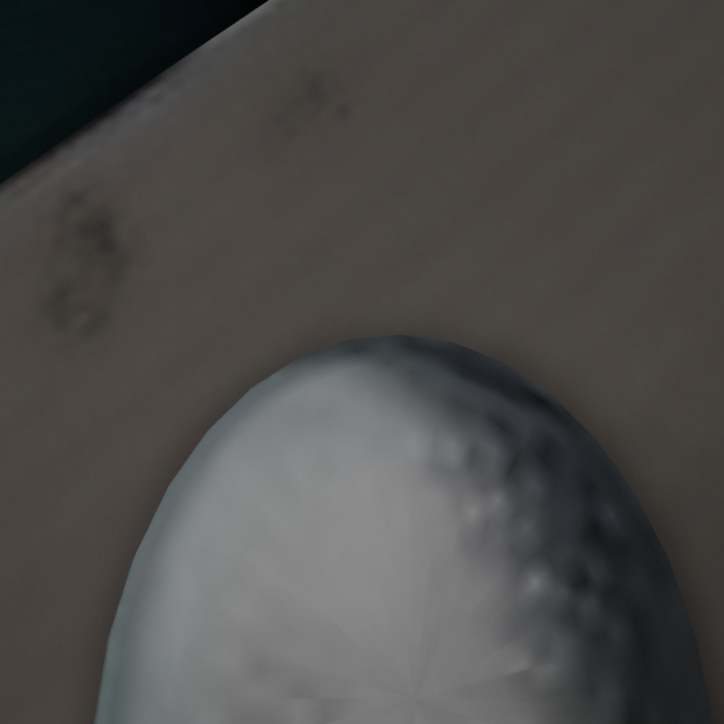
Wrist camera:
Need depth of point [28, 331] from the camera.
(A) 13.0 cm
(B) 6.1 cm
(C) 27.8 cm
A
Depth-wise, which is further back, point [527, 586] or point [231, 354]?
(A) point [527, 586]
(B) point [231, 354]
B
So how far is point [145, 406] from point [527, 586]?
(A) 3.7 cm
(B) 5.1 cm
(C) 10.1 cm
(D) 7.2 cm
B
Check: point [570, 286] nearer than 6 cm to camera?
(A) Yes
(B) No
B
